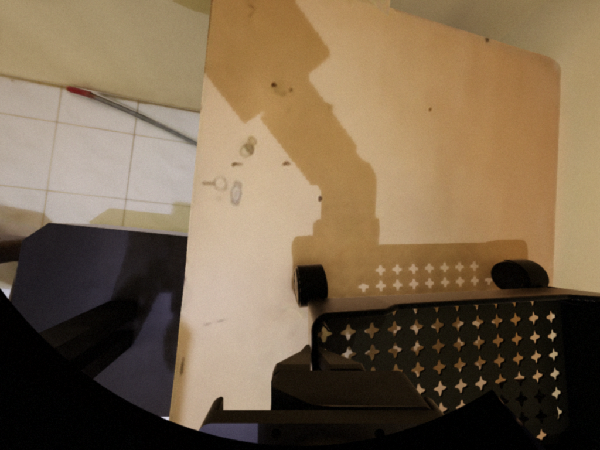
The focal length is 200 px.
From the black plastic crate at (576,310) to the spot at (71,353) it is 34.3 in.
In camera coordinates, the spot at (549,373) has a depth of 9.1 in.
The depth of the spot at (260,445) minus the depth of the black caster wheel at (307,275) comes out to -8.0 in.
